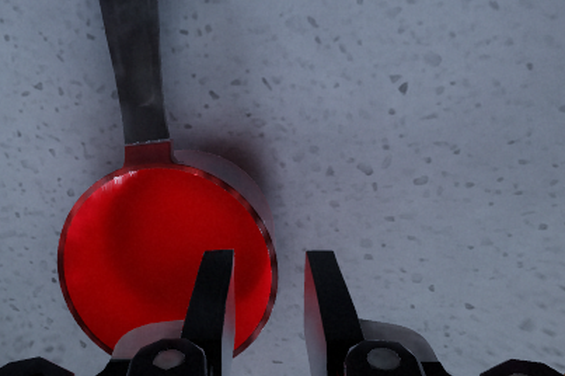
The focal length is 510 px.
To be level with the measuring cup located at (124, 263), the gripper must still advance 49 millimeters.
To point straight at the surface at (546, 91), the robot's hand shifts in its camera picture up.
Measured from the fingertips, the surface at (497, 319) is 107 millimeters away.
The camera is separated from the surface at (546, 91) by 156 millimeters.
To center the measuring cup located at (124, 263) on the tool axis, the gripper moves 49 millimeters left and 19 millimeters down.
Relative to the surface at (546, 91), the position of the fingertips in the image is lower.
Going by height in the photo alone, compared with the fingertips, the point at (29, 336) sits lower.
